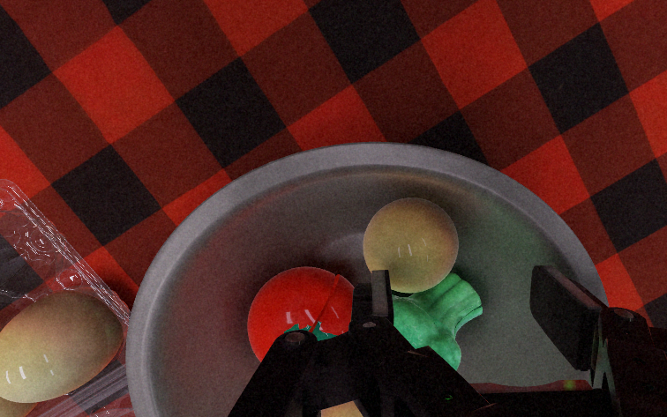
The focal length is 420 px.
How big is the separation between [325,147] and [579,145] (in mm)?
148

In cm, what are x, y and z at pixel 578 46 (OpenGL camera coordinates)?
(12.4, 8.1, -19.7)

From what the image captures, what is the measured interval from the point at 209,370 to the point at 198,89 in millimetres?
137

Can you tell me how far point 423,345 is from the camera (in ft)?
0.64

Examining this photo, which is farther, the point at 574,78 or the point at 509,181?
the point at 574,78

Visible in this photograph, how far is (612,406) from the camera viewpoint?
3.10 inches

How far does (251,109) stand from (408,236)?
107 millimetres

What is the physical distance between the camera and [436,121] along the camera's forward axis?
0.21 m

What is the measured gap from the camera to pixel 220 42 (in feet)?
0.69

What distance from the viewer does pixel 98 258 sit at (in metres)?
0.25

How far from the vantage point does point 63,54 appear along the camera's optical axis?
0.715 ft

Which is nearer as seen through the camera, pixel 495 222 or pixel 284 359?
pixel 284 359

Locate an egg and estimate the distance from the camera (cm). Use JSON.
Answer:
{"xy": [27, 360], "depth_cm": 18.9}

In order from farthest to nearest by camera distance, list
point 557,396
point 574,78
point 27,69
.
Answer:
point 27,69 → point 574,78 → point 557,396

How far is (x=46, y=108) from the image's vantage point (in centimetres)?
22.6

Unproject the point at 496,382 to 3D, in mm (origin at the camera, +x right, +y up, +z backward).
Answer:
(89, -93, -216)

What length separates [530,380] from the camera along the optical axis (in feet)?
0.65

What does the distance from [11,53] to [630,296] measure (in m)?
0.35
